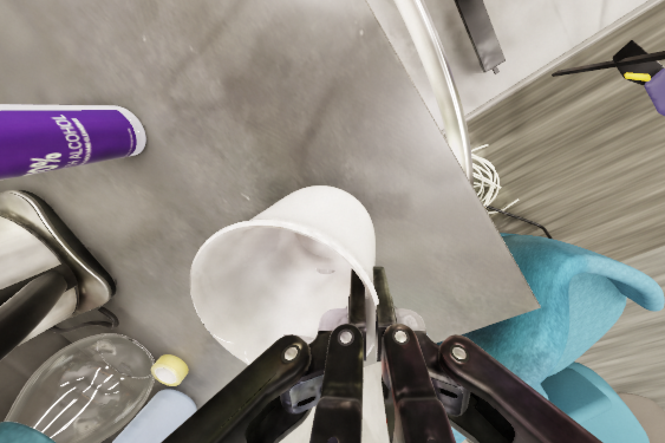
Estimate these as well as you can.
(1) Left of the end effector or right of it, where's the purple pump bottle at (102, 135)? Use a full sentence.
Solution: In the photo, the purple pump bottle at (102, 135) is found to the left of the gripper.
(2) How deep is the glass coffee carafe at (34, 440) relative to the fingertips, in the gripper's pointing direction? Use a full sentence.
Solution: The approach-axis offset between the TCP and the glass coffee carafe at (34, 440) is 37mm.
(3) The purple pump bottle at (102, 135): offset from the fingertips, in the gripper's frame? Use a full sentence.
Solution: The hand-frame displacement from the fingertips to the purple pump bottle at (102, 135) is 213mm to the left, 70mm up and 87mm forward.
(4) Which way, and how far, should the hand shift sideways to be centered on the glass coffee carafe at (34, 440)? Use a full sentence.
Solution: The side-to-side move that centers the gripper on the glass coffee carafe at (34, 440) is 338mm to the left.
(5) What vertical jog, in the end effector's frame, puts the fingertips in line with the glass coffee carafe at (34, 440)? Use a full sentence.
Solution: The up/down offset of the glass coffee carafe at (34, 440) from the tool axis, in the gripper frame, is 233mm down.
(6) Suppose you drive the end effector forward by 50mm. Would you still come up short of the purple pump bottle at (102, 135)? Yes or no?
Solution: Yes
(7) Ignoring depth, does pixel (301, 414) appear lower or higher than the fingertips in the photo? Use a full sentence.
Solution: Pixel (301, 414) is lower in the photo.
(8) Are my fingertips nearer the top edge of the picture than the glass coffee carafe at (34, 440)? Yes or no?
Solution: Yes.
